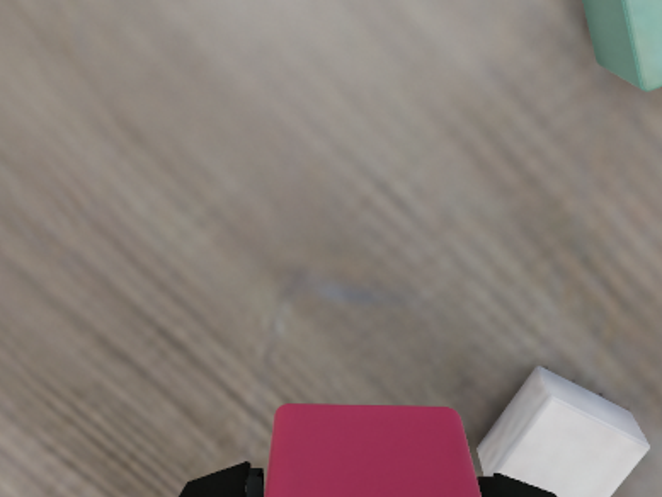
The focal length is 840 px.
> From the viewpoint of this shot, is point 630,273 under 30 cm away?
Yes
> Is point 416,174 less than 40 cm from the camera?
Yes
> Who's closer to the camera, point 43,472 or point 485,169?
Point 485,169
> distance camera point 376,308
21.0 cm
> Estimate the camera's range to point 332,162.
19.5 cm
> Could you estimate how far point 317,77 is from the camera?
18.7 cm
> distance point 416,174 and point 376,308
3.6 cm
